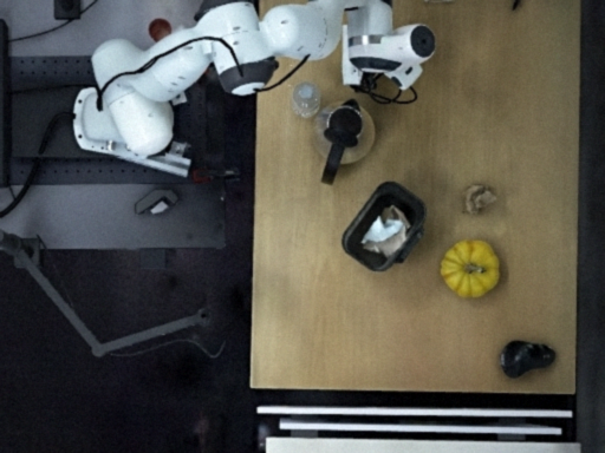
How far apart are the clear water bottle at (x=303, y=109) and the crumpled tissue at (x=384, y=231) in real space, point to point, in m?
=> 0.33 meters
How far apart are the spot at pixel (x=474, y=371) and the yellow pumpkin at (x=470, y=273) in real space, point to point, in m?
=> 0.23 meters
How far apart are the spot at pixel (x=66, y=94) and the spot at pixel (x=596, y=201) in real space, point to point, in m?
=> 1.34 meters
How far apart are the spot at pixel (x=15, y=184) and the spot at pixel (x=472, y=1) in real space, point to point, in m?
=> 1.12 meters
